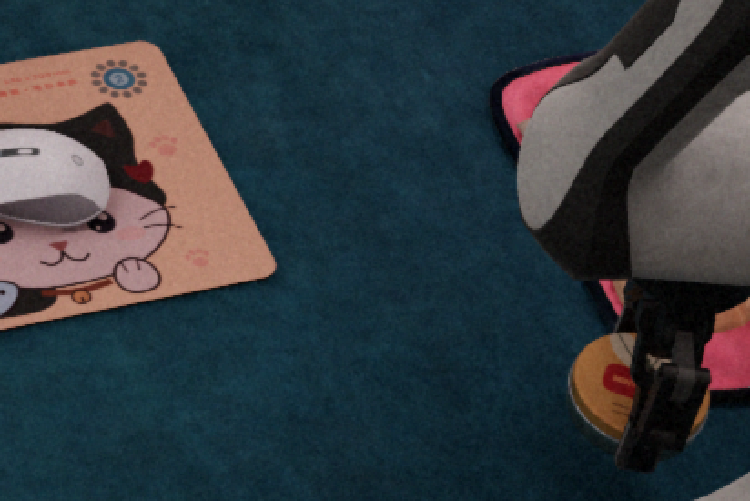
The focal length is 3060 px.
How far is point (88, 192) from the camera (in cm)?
176.4
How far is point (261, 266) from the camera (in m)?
1.77
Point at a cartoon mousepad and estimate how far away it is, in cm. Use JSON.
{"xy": [141, 132], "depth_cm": 183.4}
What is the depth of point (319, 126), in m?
1.86
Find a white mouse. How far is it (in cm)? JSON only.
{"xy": [35, 192], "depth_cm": 175.2}
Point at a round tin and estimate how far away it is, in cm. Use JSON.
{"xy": [579, 425], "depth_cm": 164.5}
